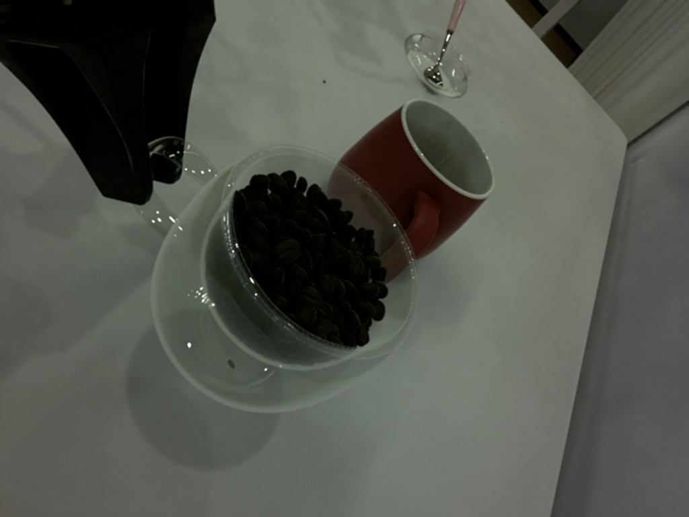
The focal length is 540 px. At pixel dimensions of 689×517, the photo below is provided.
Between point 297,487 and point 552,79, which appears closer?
point 297,487

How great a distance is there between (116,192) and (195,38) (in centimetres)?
6.6

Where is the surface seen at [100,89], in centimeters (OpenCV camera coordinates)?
(-7.6, -5.3, 17.0)

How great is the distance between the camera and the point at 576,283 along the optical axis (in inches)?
22.21

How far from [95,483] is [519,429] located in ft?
0.93

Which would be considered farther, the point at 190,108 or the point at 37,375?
the point at 190,108

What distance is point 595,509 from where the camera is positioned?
1.171ft

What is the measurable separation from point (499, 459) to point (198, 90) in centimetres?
32.2

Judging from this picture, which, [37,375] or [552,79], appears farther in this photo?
[552,79]

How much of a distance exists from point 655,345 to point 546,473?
159mm

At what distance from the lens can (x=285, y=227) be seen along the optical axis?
8.16 inches

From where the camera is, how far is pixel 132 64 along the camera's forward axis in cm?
17.0

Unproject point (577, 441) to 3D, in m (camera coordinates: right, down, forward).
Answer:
(0.184, 0.144, 0.428)

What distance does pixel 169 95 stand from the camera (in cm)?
20.4

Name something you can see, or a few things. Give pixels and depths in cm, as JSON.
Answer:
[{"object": "clear round dish", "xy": [424, 50], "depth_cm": 58.4}, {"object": "clear coffee cup", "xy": [235, 370], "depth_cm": 18.2}]

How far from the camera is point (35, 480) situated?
0.673 ft

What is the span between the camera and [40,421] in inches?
8.50

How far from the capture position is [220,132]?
364mm
